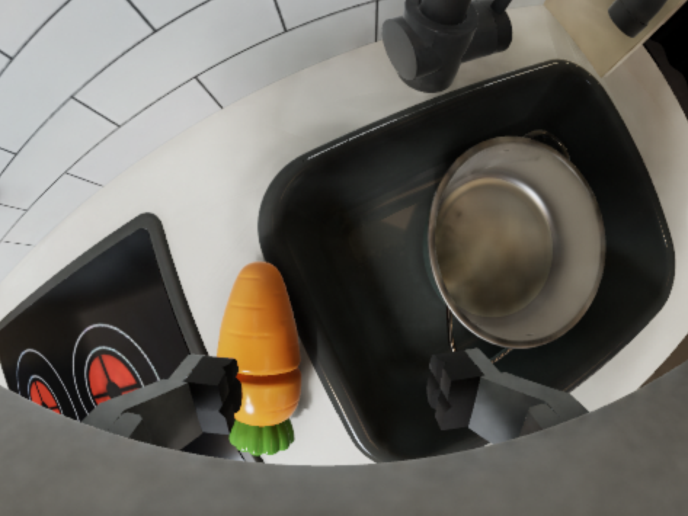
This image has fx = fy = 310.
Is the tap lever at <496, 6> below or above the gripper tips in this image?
above
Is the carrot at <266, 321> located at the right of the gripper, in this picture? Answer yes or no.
no
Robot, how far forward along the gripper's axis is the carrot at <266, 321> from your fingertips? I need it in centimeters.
3.0 cm
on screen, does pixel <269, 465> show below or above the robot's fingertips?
below
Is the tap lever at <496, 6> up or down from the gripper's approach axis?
up
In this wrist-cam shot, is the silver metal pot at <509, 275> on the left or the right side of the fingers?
right
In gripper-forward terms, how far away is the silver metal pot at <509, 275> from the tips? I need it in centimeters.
10.7 cm
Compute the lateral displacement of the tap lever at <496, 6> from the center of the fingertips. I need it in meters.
0.078 m right
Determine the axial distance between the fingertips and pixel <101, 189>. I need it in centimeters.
9.2 cm
